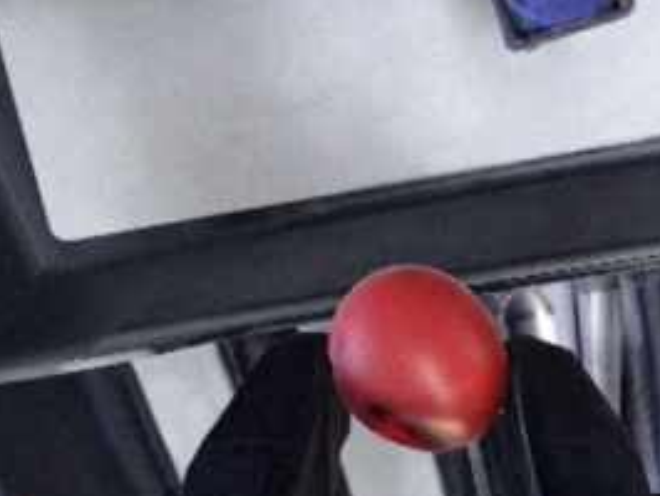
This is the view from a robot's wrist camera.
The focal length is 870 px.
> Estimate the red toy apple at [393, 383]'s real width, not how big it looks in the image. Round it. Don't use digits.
three centimetres
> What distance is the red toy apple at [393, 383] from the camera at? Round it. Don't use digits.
fourteen centimetres
